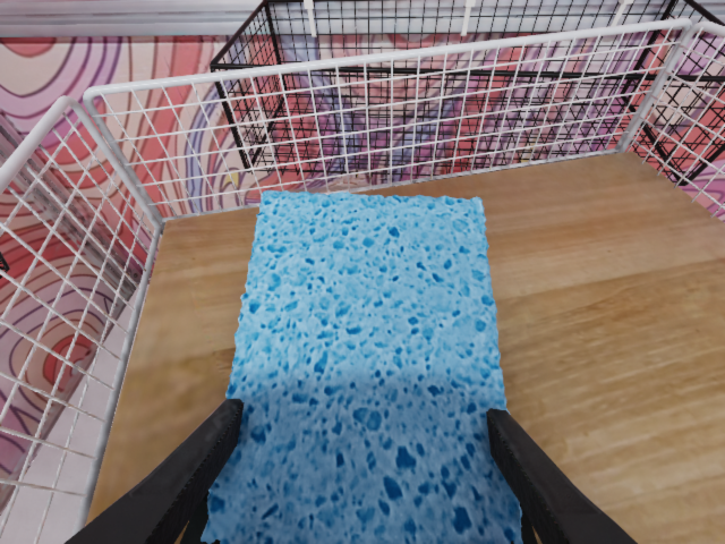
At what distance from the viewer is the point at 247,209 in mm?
197

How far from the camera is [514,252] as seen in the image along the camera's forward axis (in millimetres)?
168

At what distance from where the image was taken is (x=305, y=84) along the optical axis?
0.418 m

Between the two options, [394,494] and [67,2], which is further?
[67,2]

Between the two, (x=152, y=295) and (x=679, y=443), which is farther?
(x=152, y=295)

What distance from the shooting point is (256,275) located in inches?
4.07

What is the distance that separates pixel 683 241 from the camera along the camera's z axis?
168mm

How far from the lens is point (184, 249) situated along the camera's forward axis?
17.8cm

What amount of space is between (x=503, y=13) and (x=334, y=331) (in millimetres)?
362

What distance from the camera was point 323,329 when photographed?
0.097m

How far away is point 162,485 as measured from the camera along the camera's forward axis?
6.2cm

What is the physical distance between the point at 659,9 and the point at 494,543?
1.389ft

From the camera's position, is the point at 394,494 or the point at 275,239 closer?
the point at 394,494

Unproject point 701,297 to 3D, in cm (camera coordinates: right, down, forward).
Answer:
(14.6, 1.1, 14.8)

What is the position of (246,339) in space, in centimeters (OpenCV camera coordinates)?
(-3.2, 1.9, 9.6)

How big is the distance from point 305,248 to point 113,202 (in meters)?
0.642

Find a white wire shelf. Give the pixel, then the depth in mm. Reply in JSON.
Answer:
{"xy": [597, 341], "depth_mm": 136}

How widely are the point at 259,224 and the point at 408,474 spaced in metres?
0.082
